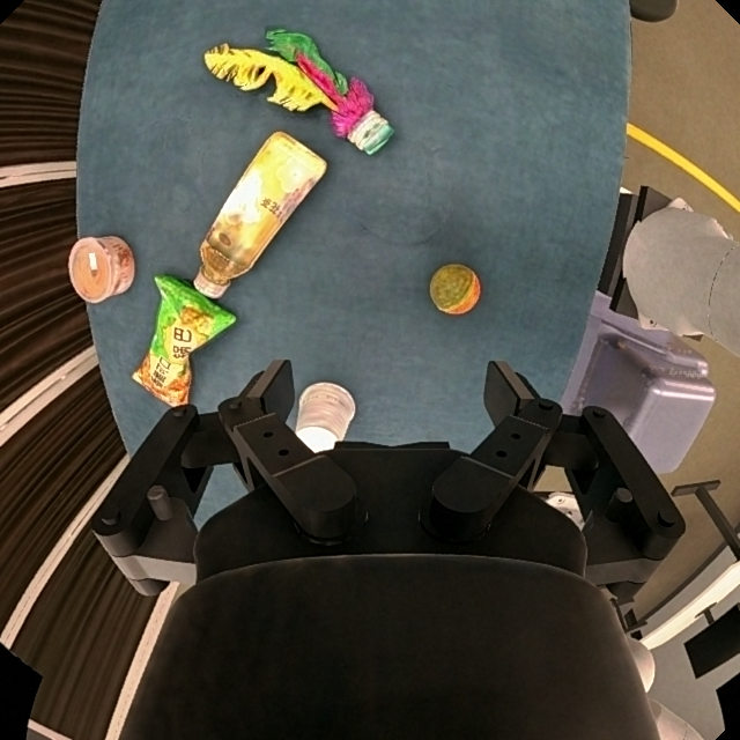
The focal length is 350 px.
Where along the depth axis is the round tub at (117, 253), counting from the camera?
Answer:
345 mm.
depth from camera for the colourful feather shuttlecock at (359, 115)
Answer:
274 mm.
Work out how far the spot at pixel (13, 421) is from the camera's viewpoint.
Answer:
497 mm.
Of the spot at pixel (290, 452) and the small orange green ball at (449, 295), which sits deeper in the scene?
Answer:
The small orange green ball at (449, 295).
